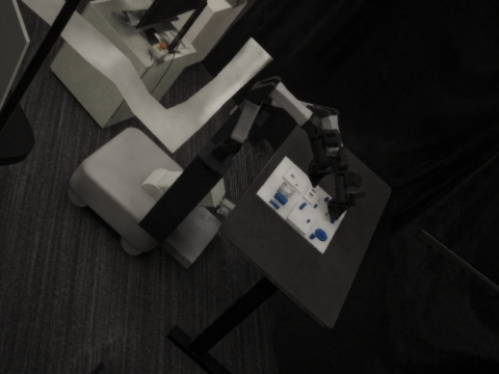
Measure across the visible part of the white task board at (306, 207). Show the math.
True size ≈ 38.8 cm
Edges: (270, 174), (334, 233)
Apparent size = √((334 − 270)² + (233 − 174)²) = 87 px
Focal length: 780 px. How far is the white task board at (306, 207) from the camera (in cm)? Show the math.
Distance from the camera = focal length × true size / apparent size = 780 × 38.8 / 87 = 347.9 cm
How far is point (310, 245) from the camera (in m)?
3.314
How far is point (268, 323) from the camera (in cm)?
399.2
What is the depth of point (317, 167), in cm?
313.8
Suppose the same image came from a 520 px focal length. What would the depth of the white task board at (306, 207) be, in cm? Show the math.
Distance from the camera = focal length × true size / apparent size = 520 × 38.8 / 87 = 231.9 cm
